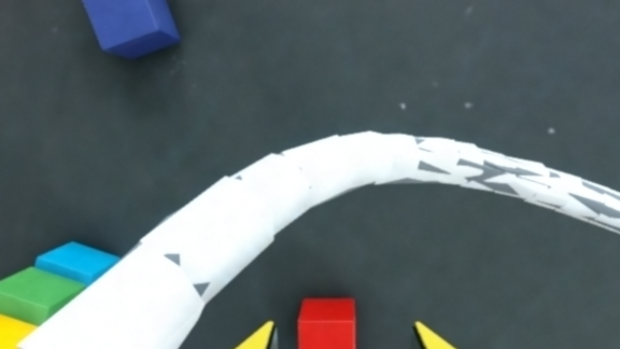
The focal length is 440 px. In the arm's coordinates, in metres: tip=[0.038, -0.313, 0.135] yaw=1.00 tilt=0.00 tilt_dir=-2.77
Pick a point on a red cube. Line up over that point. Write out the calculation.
Red cube: pixel (320, 333)
Going straight down, the gripper lands at: (346, 285)
Gap right in the image ≈ -0.014 m
Gap up in the image ≈ -0.015 m
Image right, in the arm's axes = (cos(yaw), sin(yaw)) = (cos(1.00), sin(1.00)) = (0.540, 0.841)
Image up, in the arm's axes = (-sin(yaw), cos(yaw)) = (-0.841, 0.540)
Move = gap right × image right + gap up × image up = -0.014 × (0.540, 0.841) + (-0.015) × (-0.841, 0.540) = (0.005, -0.020) m
Target = tip + move = (0.038, -0.313) + (0.005, -0.020) = (0.043, -0.333) m
Length of the move = √(0.005² + (-0.020)²) = 0.021 m
Lined up to begin with (within 0.02 m)? 0.021 ≥ 0.02, so no
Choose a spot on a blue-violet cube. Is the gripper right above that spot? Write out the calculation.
Blue-violet cube: pixel (130, 25)
Going straight down, the gripper lands at: (346, 285)
Gap right in the image ≈ -0.104 m
Gap up in the image ≈ 0.142 m
Image right, in the arm's axes = (cos(yaw), sin(yaw)) = (cos(1.00), sin(1.00)) = (0.540, 0.841)
Image up, in the arm's axes = (-sin(yaw), cos(yaw)) = (-0.841, 0.540)
Move = gap right × image right + gap up × image up = -0.104 × (0.540, 0.841) + 0.142 × (-0.841, 0.540) = (-0.176, -0.011) m
Target = tip + move = (0.038, -0.313) + (-0.176, -0.011) = (-0.138, -0.324) m
Length of the move = √((-0.176)² + (-0.011)²) = 0.176 m
Lined up (within 0.02 m)? 0.176 ≥ 0.02, so no
